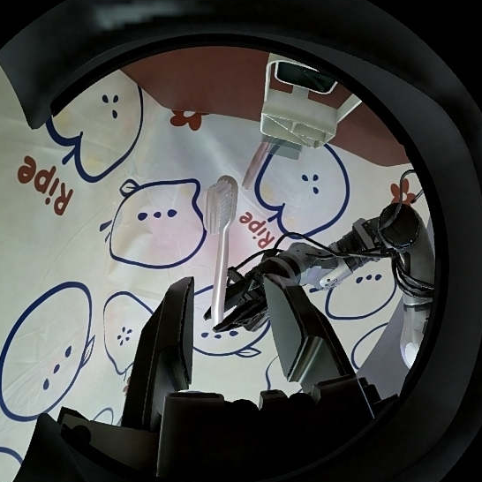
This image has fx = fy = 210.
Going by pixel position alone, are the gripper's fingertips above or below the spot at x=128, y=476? The gripper's fingertips appear above the spot at x=128, y=476 in the photo.
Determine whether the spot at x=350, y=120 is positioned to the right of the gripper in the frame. Yes
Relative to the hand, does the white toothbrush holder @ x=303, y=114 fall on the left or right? Easy: right.
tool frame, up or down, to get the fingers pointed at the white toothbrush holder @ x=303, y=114 Go up.
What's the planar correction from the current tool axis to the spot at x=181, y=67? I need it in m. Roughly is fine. Move 0.06 m left and 0.22 m up.
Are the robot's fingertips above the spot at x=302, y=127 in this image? No.
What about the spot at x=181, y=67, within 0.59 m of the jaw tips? Yes
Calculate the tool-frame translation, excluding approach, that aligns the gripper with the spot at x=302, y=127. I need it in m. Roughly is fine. Shift 0.10 m right and 0.10 m up.
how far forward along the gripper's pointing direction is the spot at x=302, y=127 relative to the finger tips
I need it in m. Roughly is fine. Looks like 0.16 m.
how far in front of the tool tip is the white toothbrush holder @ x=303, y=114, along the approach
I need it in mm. 129 mm more.
